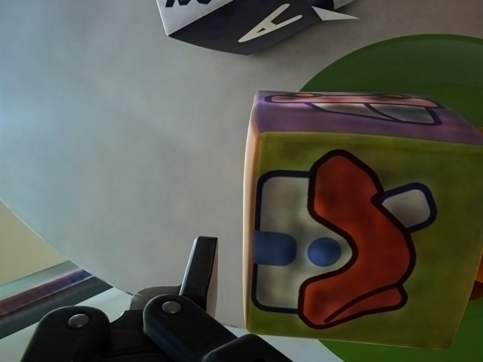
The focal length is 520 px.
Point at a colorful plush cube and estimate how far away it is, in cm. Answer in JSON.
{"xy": [408, 258], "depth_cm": 16.9}
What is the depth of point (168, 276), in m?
0.419
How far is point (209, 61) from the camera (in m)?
0.360
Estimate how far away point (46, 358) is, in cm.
9.6
